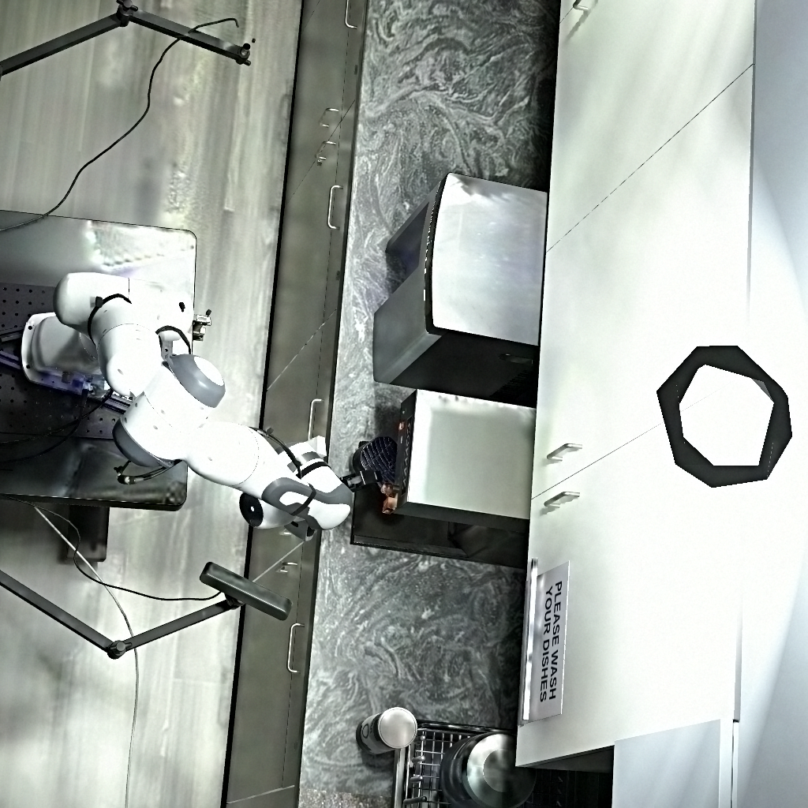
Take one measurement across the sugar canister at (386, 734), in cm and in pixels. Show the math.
Real size: about 7.6 cm
Edge pixels: (380, 713), (392, 750)
Size in pixels = sqrt((392 - 380)^2 + (750 - 713)^2) = 39 px
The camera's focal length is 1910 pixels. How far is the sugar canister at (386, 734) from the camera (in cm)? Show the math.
Distance from the camera = focal length * real size / size in pixels = 1910 * 7.6 / 39 = 372.2 cm
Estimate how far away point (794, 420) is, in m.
2.54
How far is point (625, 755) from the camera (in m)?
2.88
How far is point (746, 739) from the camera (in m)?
2.55
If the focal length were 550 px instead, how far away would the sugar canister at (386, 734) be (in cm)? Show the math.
Distance from the camera = focal length * real size / size in pixels = 550 * 7.6 / 39 = 107.2 cm
